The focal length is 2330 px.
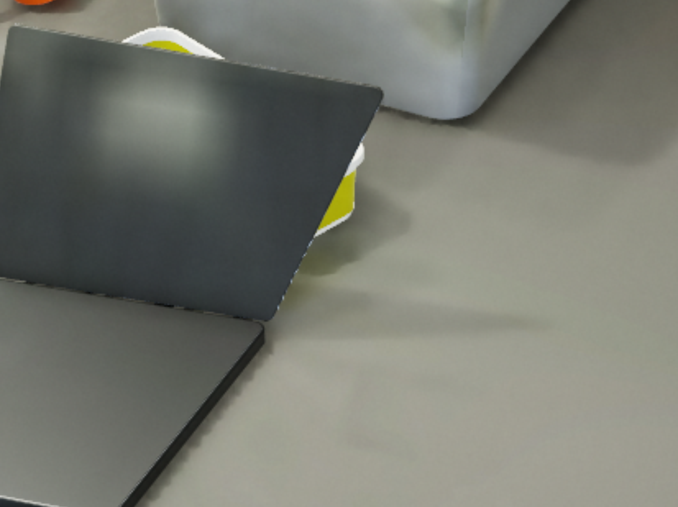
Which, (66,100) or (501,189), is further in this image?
(501,189)

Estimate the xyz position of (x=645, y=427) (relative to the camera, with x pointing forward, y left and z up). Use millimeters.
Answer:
(1463, -193, -110)

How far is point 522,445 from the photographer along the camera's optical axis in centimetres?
145.4

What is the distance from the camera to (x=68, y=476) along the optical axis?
1.43m

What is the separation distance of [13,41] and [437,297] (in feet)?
1.09

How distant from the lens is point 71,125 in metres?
1.55

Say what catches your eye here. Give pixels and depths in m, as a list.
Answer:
- laptop (109, 199): 1.553 m

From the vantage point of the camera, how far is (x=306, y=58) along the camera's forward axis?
175.9cm

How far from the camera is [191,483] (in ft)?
4.72

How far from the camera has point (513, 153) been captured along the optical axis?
1707 mm

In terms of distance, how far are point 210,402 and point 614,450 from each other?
0.846ft

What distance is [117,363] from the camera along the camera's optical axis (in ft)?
4.96

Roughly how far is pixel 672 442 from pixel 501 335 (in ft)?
0.49

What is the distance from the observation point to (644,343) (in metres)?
1.53

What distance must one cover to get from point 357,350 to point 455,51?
27.2 cm

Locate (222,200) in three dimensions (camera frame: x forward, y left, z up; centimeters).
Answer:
(153.0, 7.7, 3.5)

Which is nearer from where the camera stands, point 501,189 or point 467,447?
point 467,447
